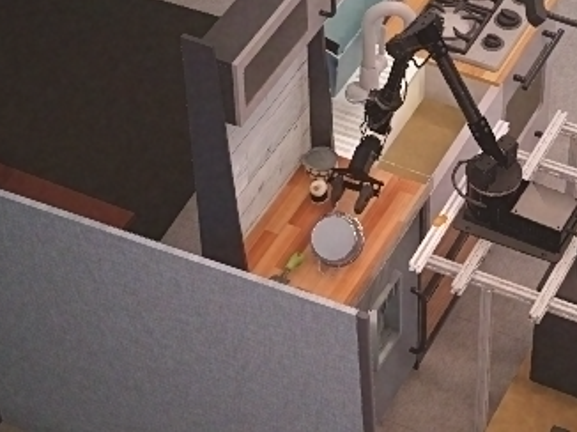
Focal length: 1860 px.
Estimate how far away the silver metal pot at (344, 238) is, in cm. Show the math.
Real span ~ 10.1 cm
Edge pixels: (317, 259), (357, 219)
Span in pixels = sqrt((357 - 317)**2 + (259 - 219)**2) = 57 px
Distance = focal length * real span / span in pixels = 1860 * 10.1 / 57 = 329.6 cm
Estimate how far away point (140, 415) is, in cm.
341.4
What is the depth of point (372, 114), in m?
3.30
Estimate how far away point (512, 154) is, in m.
3.19
